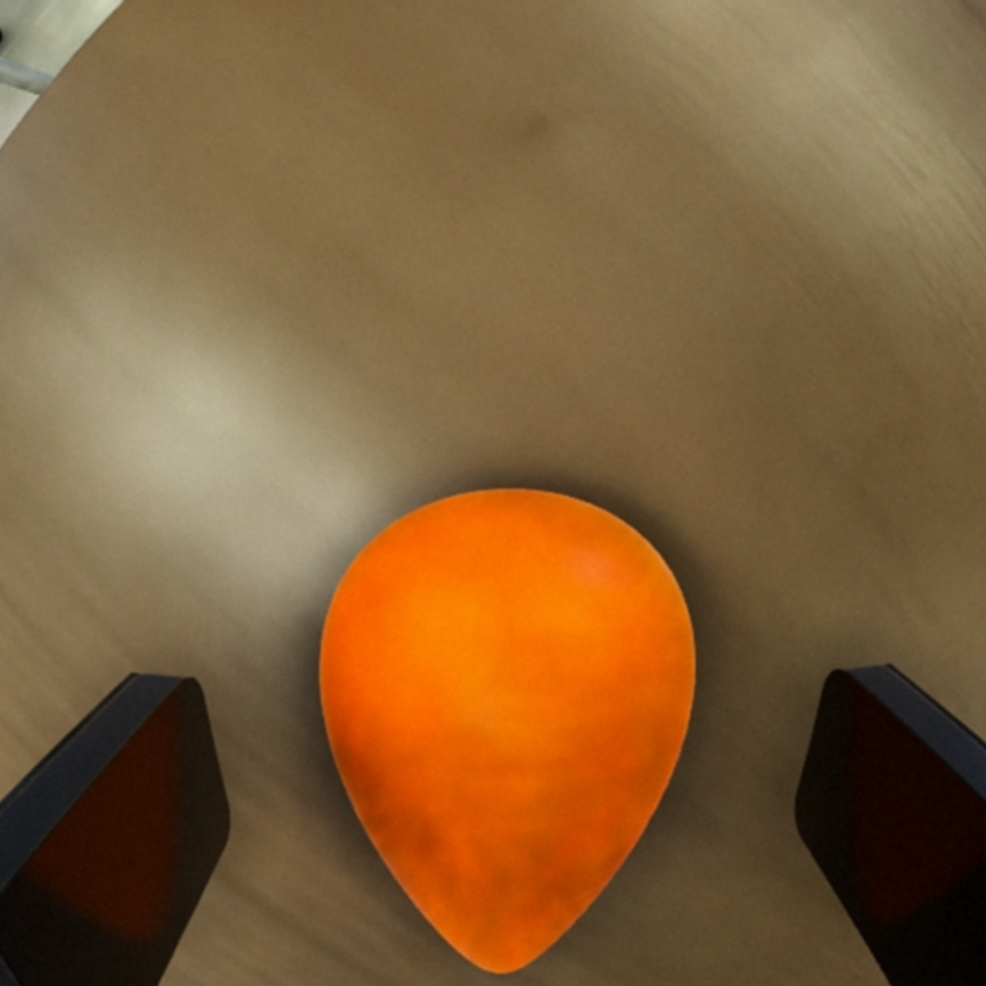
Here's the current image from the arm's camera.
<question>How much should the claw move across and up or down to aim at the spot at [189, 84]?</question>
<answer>Roughly 5 centimetres to the left and 8 centimetres up.</answer>
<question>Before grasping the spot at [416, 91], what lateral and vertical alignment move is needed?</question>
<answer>Just 1 centimetre to the left and 8 centimetres up.</answer>
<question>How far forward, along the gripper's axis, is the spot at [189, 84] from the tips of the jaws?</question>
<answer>About 2 centimetres, forward only.</answer>
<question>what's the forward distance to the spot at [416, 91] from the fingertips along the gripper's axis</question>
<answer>2 centimetres.</answer>
